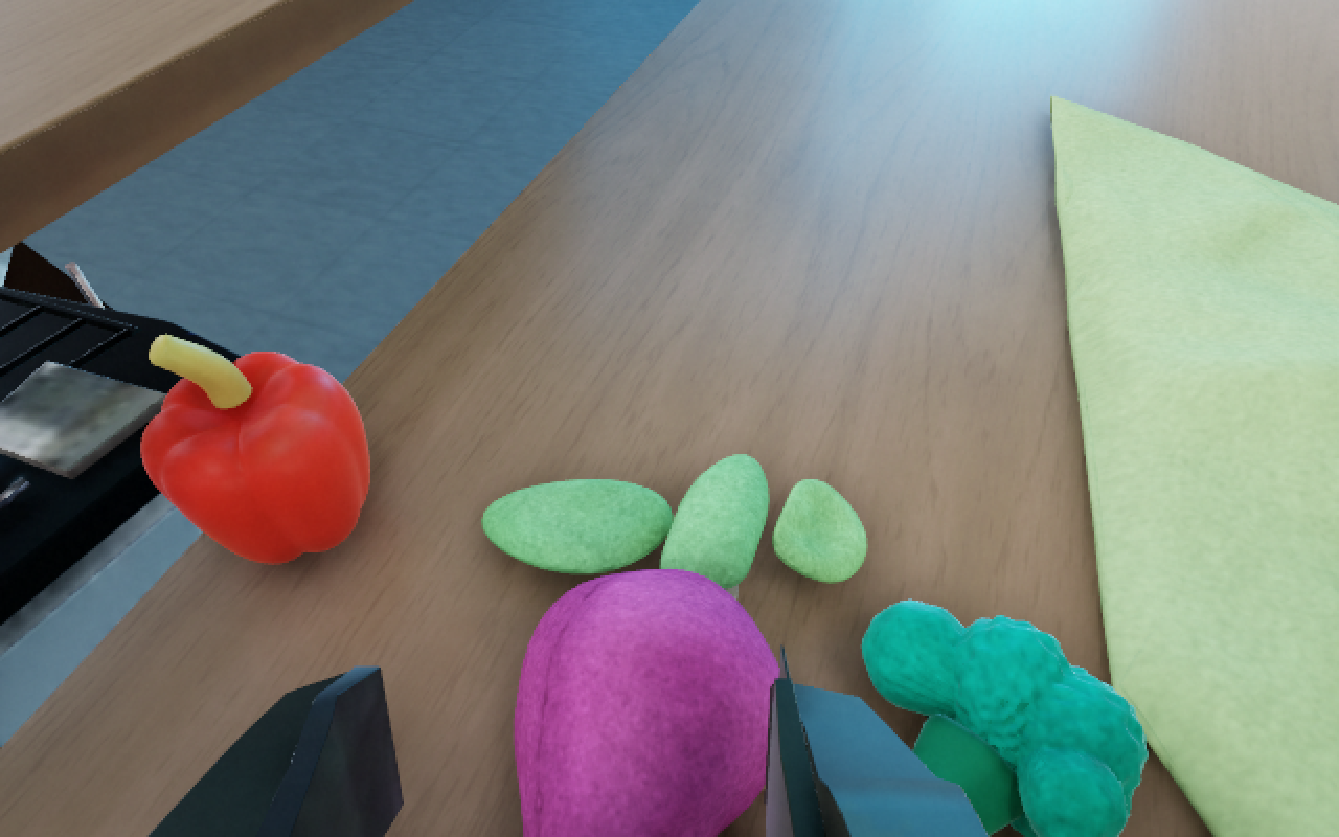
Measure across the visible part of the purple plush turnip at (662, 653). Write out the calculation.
True span ≈ 4.8 cm
Edges: (521, 673), (765, 640)
Span in the image = √((765 - 521)² + (673 - 640)²) = 246 px
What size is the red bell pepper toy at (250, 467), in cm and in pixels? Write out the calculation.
True span ≈ 4.9 cm
Edges: (237, 554), (269, 351)
Span in the image = √((269 - 237)² + (554 - 351)²) = 206 px
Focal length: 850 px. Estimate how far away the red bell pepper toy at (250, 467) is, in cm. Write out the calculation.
Distance from the camera = focal length × true span / span in the image = 850 × 4.9 / 206 = 20.2 cm
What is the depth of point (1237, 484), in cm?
21.5
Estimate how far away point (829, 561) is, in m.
0.201
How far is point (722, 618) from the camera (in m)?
0.165
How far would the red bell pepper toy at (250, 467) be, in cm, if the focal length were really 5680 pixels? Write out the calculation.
Distance from the camera = focal length × true span / span in the image = 5680 × 4.9 / 206 = 135.1 cm
